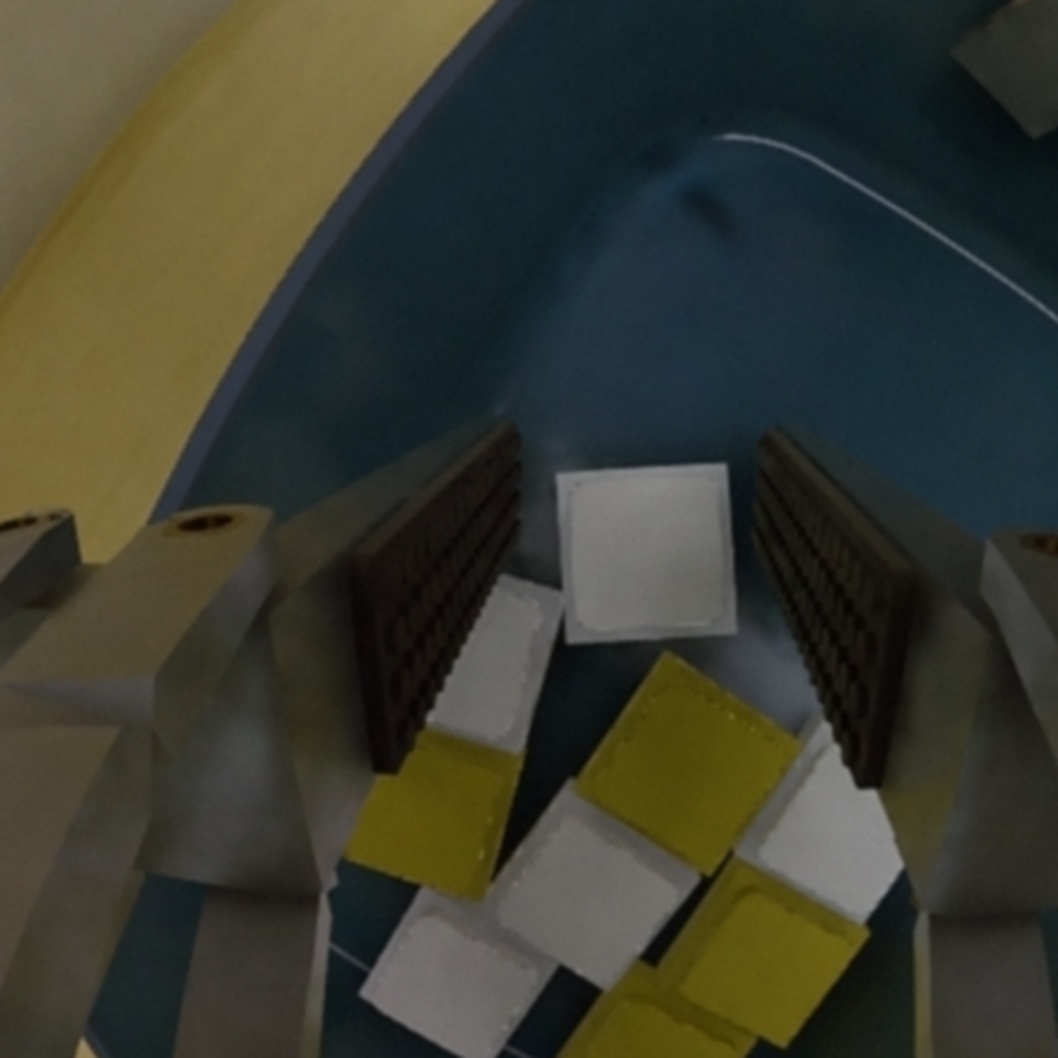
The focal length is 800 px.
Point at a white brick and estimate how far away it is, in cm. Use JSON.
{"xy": [674, 527], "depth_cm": 14.1}
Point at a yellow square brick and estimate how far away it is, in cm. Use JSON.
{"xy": [712, 770], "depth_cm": 14.2}
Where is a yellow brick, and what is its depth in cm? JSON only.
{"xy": [749, 972], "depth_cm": 14.2}
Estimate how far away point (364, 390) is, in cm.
12.3
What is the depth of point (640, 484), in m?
0.140
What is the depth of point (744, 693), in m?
0.155
